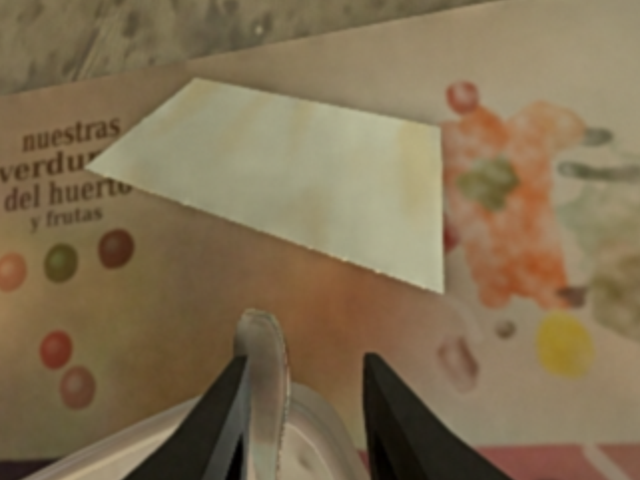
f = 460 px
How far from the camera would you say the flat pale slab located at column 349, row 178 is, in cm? 16.7 cm
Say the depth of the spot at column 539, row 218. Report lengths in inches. 6.3 in
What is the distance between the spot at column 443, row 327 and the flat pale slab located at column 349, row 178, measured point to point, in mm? 60 mm
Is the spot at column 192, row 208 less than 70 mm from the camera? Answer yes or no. no
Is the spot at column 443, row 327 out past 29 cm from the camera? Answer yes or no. no
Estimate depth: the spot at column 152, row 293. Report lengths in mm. 180 mm
